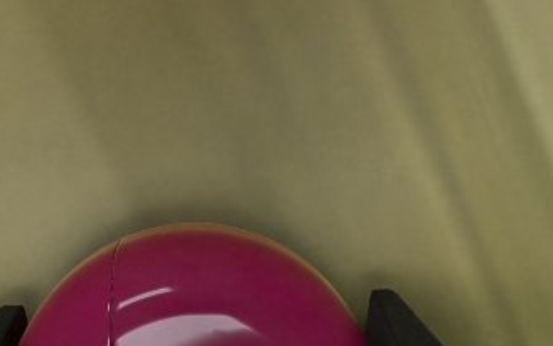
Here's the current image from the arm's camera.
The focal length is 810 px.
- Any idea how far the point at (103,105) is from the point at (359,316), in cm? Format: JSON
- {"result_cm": 4.9}
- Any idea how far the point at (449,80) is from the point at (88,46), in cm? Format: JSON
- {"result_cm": 5.2}
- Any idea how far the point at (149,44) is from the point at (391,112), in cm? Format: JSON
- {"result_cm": 3.6}
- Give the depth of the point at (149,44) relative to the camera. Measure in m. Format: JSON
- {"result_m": 0.115}
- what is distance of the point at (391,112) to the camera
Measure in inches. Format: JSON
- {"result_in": 4.7}
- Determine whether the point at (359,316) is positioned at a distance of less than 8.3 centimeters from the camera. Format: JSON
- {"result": false}
